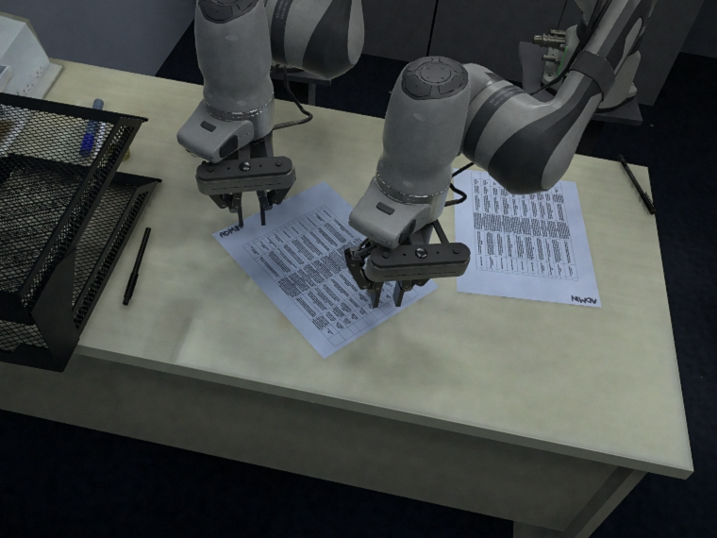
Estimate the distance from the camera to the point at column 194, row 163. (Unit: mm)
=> Roughly 1163 mm.
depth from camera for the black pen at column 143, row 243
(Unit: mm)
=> Roughly 1024 mm.
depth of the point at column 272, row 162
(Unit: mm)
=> Roughly 871 mm.
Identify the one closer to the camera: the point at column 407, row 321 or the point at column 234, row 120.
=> The point at column 234, row 120.
